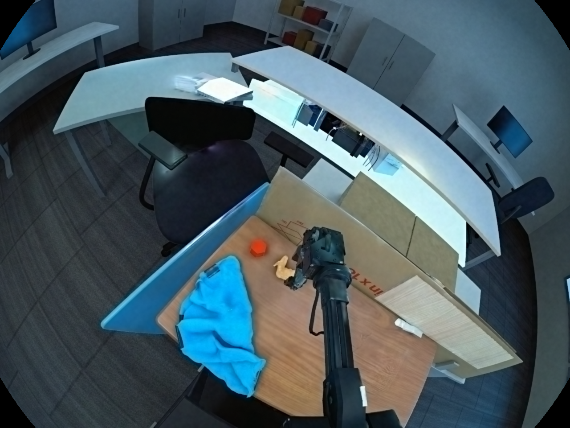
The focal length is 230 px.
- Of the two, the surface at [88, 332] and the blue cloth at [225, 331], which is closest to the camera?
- The blue cloth at [225, 331]
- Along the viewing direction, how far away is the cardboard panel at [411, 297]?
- 44.6 centimeters
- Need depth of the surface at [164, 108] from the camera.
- 71.9 centimeters
